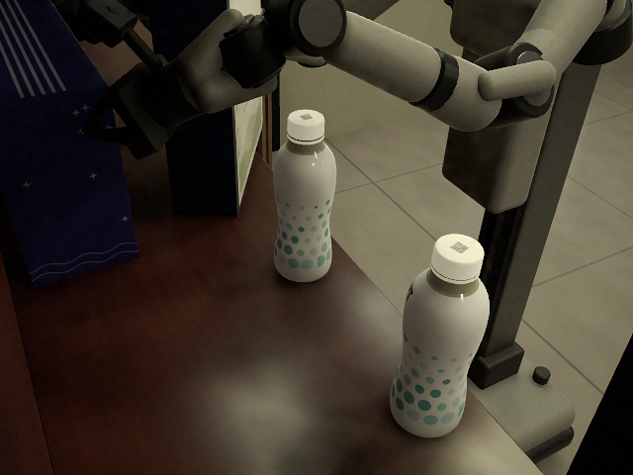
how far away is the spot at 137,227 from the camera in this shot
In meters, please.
I'd estimate 0.850 m.
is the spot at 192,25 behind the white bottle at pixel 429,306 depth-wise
Yes
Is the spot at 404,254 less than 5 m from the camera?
Yes
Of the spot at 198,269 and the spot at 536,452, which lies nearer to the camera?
The spot at 198,269 sits closer.
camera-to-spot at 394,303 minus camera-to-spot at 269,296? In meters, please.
It's 1.374 m farther away.
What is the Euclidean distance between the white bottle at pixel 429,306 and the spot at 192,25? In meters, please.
It comes to 0.423 m.
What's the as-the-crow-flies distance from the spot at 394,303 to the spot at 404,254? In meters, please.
Estimated: 0.264 m.
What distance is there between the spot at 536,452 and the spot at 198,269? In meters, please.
Just about 1.140 m.
